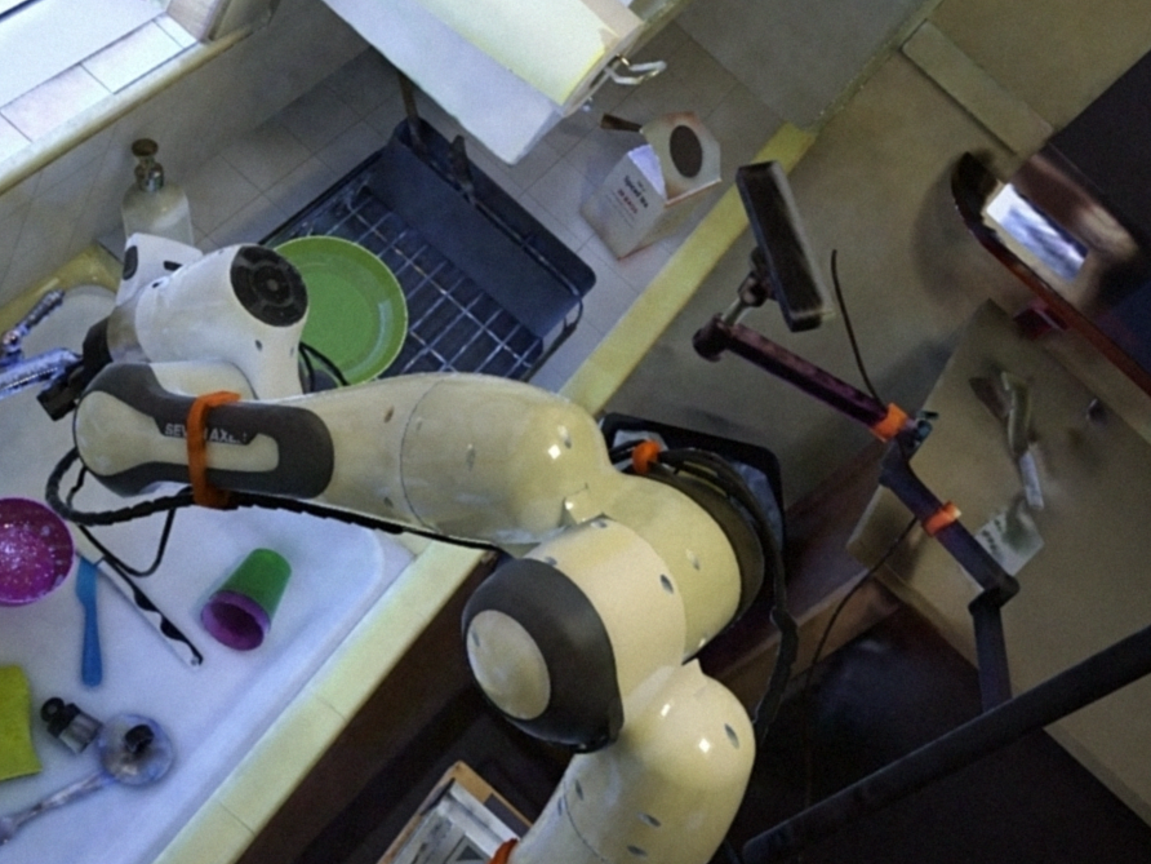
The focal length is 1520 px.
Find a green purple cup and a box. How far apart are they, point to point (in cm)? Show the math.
Green purple cup: at (229, 627), depth ≈ 174.7 cm
Box: at (689, 158), depth ≈ 206.9 cm
Offset in the image plane ≈ 81.2 cm
Depth offset = 206.9 - 174.7 = 32.2 cm
Straight-line distance = sqrt(offset in the image plane^2 + depth offset^2) = sqrt(81.2^2 + 32.2^2) = 87.4 cm
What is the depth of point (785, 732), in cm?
241.7
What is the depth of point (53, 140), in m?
1.422
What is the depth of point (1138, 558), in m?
2.319
